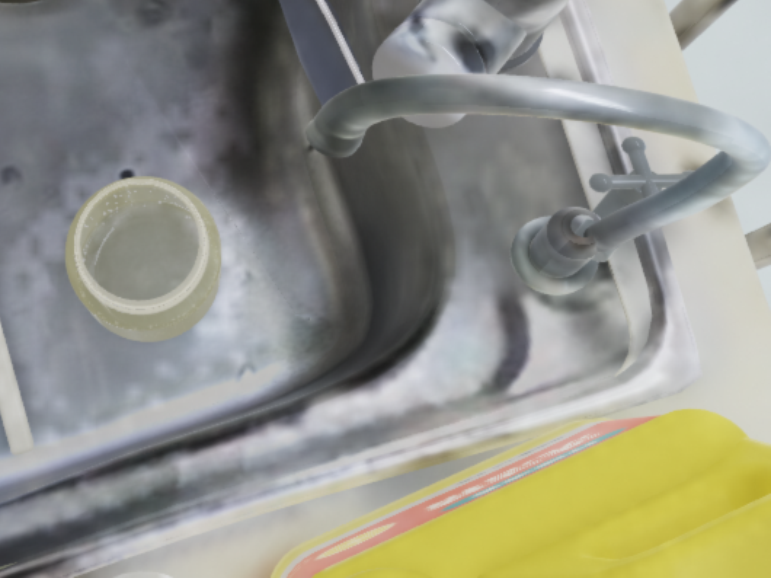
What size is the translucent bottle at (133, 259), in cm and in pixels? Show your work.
Real size ≈ 7.3 cm
Opposite edges: (65, 259), (220, 259)
Size in the image = 220 − 65 = 155 px
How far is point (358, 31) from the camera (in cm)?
63.2
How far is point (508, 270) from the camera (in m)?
0.60
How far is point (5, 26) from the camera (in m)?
0.80
